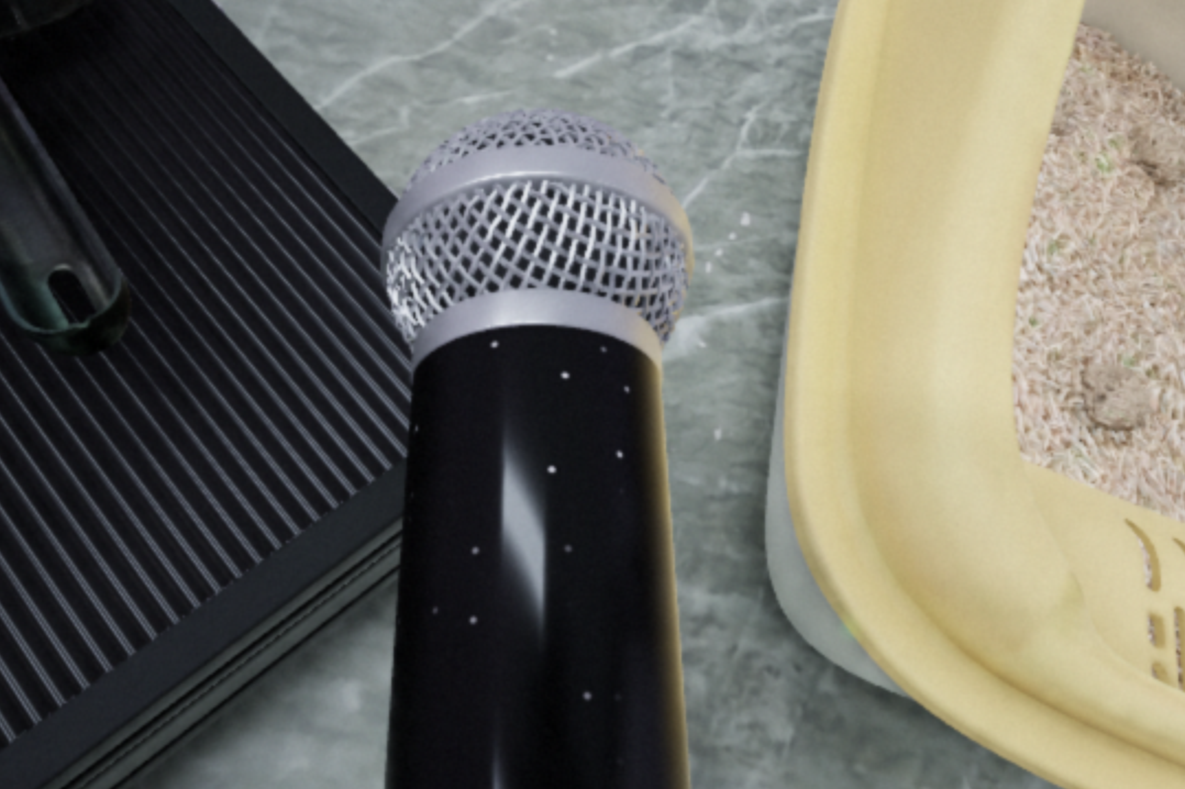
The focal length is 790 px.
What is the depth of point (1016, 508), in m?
0.161
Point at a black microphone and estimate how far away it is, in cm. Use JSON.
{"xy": [526, 691], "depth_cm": 8.7}
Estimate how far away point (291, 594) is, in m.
0.177
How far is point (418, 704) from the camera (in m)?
0.093
